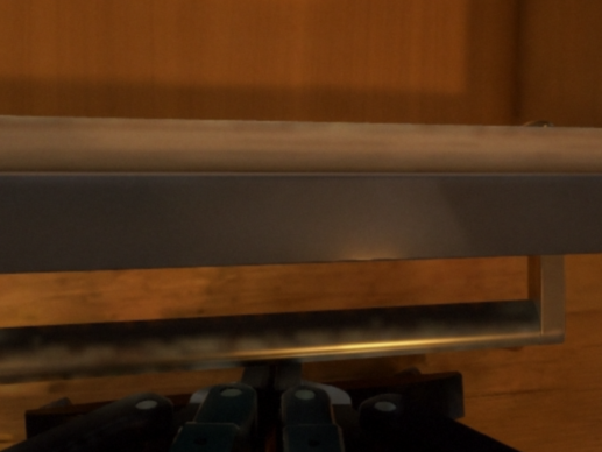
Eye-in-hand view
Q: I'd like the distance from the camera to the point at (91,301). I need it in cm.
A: Relative to the camera, the point at (91,301) sits at a depth of 99 centimeters.
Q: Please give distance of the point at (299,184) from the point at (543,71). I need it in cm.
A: Measured in 3D, the distance from the point at (299,184) to the point at (543,71) is 16 centimeters.
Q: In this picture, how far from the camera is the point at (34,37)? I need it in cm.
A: In this image, the depth of the point at (34,37) is roughly 24 centimeters.
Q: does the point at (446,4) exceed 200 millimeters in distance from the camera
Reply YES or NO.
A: YES
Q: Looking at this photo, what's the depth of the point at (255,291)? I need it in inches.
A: From the lens, the point at (255,291) is about 41 inches away.
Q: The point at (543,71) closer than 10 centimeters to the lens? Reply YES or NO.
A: NO
